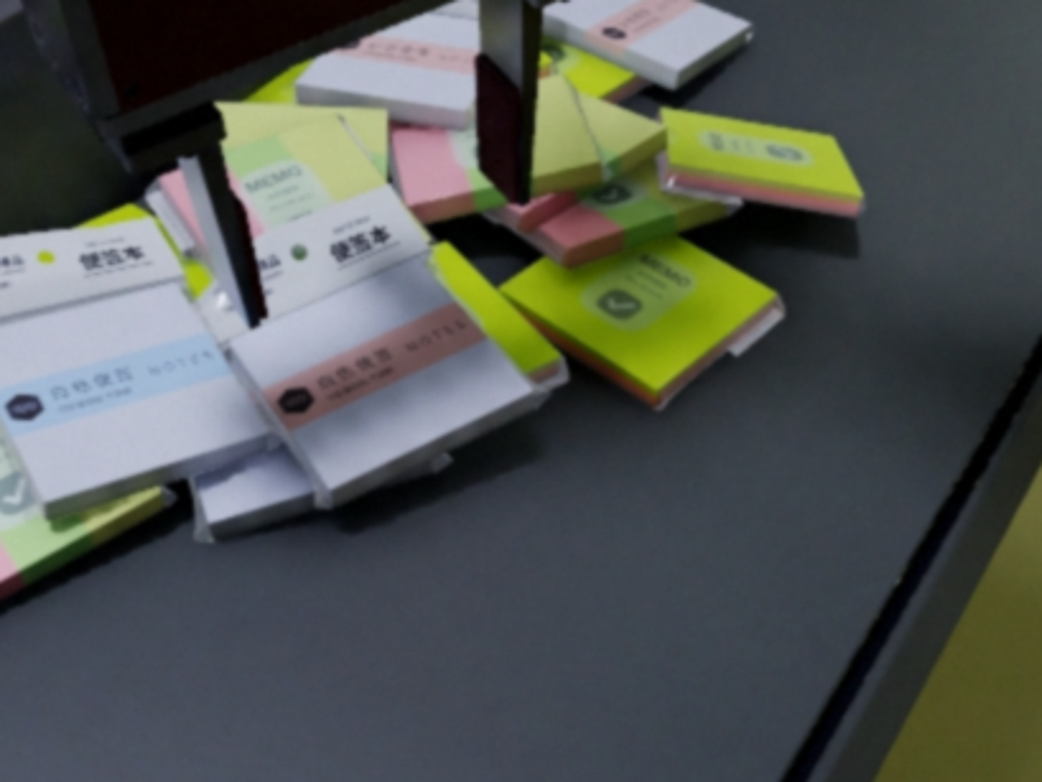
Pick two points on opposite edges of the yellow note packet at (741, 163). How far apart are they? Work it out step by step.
Actual size ≈ 7.8 cm
Opposite edges: (662, 150), (855, 182)
Apparent size = √((855 - 662)² + (182 - 150)²) = 196 px
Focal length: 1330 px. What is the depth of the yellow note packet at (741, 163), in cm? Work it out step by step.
Distance = focal length · actual size / apparent size = 1330 · 7.8 / 196 = 52.9 cm
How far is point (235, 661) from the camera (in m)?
0.410
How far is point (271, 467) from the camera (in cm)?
44.3
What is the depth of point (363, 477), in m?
0.425
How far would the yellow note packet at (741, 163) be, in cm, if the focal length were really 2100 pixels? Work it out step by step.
Distance = focal length · actual size / apparent size = 2100 · 7.8 / 196 = 83.6 cm
